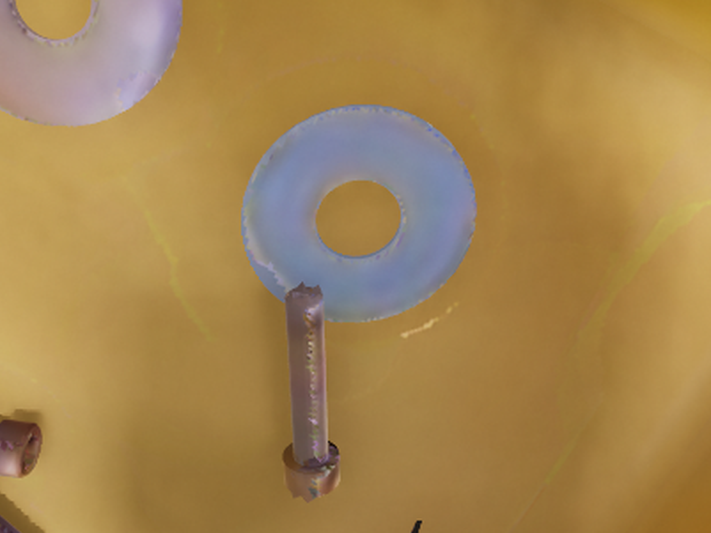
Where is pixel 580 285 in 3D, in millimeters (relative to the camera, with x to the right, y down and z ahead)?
(34, 3, 110)

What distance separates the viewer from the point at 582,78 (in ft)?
0.322

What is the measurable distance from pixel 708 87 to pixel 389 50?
0.043 meters

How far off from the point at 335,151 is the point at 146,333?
0.041 metres

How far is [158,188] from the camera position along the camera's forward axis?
0.335 ft

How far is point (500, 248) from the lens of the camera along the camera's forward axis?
107 mm

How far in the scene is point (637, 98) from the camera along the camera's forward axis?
0.099 m

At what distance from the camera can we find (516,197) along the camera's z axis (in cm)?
10.4

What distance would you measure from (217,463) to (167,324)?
2.6 cm

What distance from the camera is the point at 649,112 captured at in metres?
0.100

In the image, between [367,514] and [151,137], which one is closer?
[151,137]

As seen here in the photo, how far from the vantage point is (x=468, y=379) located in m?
0.115

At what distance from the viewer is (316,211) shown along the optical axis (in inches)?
4.02

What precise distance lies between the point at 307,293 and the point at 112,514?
0.056 meters

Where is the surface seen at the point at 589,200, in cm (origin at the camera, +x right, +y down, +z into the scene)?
(3.4, -0.9, 10.5)

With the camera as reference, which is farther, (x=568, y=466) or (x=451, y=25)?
(x=568, y=466)
